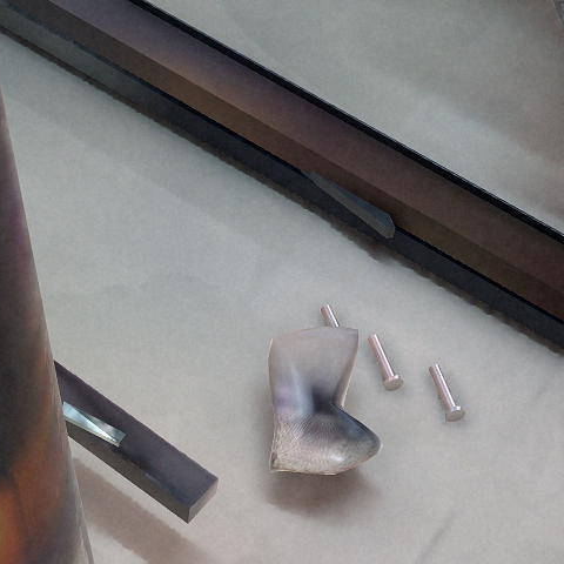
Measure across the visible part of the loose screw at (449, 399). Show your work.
True size ≈ 3.1 cm
Endpoints: (437, 364), (457, 420)
Apparent size = √((457 - 437)² + (420 - 364)²) = 59 px
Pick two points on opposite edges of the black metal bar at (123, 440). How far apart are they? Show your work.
True size ≈ 2.3 cm
Endpoints: (106, 464), (138, 420)
Apparent size = √((138 - 106)² + (464 - 420)²) = 54 px
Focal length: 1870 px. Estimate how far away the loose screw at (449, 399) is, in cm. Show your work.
Distance = focal length · true size / apparent size = 1870 · 3.1 / 59 = 98.3 cm
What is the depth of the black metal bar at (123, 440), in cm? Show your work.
Distance = focal length · true size / apparent size = 1870 · 2.3 / 54 = 79.6 cm
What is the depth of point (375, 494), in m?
0.884
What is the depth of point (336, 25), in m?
1.062
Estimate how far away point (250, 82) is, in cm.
96.6
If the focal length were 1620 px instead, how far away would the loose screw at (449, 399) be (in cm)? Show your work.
Distance = focal length · true size / apparent size = 1620 · 3.1 / 59 = 85.1 cm
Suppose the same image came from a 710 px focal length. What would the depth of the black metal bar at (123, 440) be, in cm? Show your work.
Distance = focal length · true size / apparent size = 710 · 2.3 / 54 = 30.2 cm
